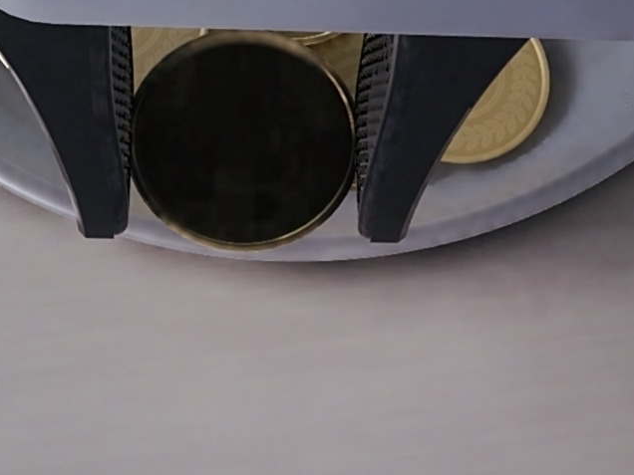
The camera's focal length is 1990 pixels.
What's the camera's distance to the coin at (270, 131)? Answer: roughly 11.3 inches
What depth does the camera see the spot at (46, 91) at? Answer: roughly 9.7 inches
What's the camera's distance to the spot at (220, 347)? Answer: roughly 13.6 inches
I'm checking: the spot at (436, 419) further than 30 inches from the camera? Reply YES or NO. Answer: NO
